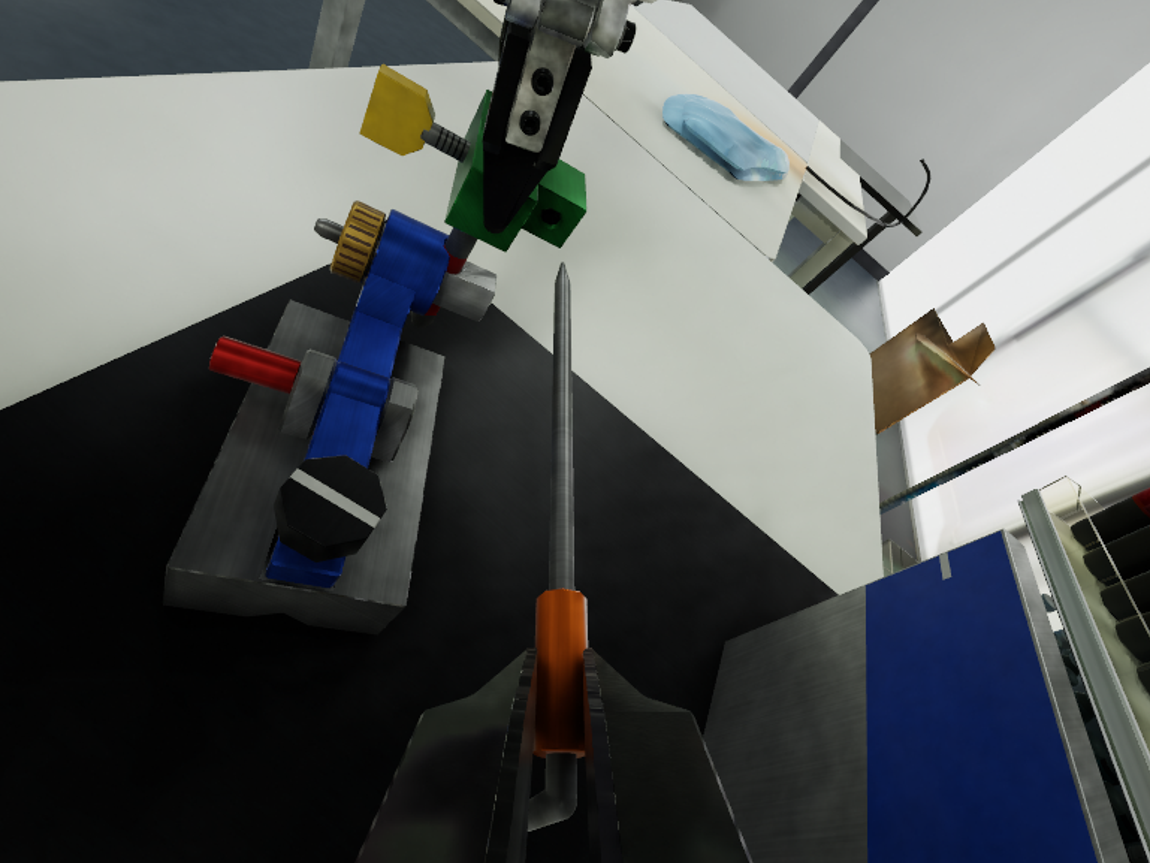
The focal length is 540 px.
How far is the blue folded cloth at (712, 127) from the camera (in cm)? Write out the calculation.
Actual size ≈ 25.4 cm
Opposite edges: (670, 95), (779, 179)
Size in the image = √((779 - 670)² + (179 - 95)²) = 138 px
Depth = focal length · actual size / size in the image = 540 · 25.4 / 138 = 99.4 cm
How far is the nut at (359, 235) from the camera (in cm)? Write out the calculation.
Actual size ≈ 2.8 cm
Opposite edges: (344, 278), (370, 206)
Size in the image = √((370 - 344)² + (278 - 206)²) = 77 px
Depth = focal length · actual size / size in the image = 540 · 2.8 / 77 = 19.6 cm
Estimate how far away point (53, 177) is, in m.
0.247
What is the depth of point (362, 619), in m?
0.175
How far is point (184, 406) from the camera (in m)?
0.197
